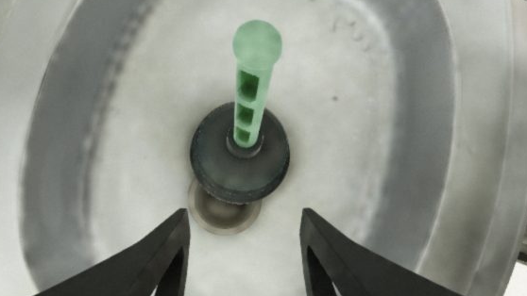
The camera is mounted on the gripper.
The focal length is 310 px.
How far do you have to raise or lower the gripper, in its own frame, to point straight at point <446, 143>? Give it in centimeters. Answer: down by 1.6 centimeters
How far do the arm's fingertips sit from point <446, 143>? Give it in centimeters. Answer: approx. 17.8 centimeters
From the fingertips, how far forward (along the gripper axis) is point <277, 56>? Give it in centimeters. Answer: approx. 3.7 centimeters
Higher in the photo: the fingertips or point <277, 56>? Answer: point <277, 56>
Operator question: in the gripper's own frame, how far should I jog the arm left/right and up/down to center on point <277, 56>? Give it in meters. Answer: right by 0.014 meters, up by 0.056 meters
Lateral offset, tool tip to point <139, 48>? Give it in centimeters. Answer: left by 10.8 centimeters
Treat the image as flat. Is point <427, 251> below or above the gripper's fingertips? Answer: below
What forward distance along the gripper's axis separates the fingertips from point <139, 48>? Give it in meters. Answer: approx. 0.213 meters
